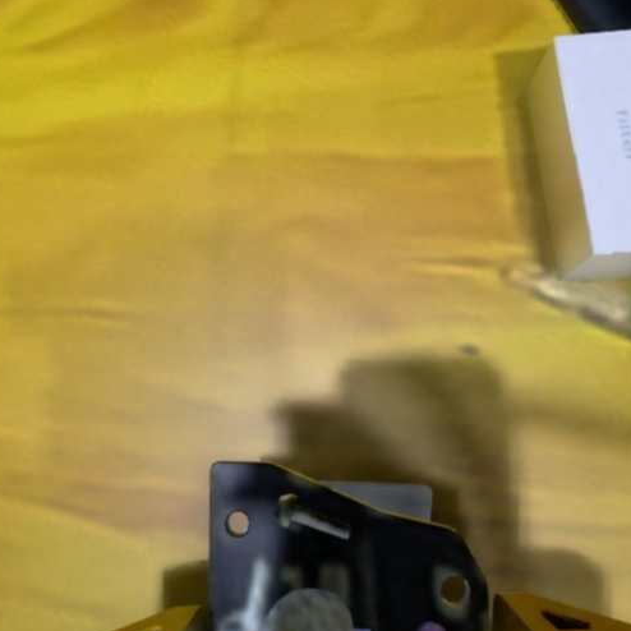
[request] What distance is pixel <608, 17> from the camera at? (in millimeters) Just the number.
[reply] 153
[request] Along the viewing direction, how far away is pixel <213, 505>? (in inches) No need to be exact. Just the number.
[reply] 4
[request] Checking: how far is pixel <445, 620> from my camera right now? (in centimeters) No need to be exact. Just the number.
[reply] 8
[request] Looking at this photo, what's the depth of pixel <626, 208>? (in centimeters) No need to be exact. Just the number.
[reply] 12
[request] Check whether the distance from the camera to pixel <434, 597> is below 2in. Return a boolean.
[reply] false
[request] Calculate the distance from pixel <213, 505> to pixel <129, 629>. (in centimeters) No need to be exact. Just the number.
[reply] 2
